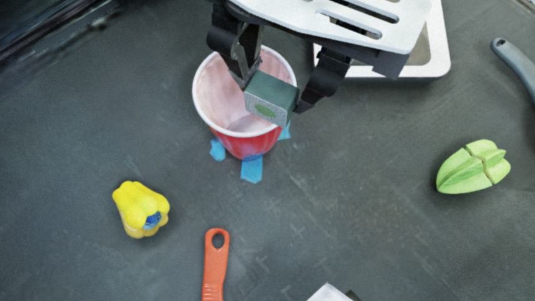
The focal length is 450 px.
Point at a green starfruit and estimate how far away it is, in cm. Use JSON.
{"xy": [466, 173], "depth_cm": 46.4}
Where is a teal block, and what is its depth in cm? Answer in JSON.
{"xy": [269, 90], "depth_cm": 33.8}
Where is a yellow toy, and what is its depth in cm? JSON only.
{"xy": [137, 198], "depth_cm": 46.8}
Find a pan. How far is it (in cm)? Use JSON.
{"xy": [532, 79], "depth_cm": 50.4}
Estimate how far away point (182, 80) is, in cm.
56.5
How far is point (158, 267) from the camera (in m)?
0.486
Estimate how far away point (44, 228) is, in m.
0.509
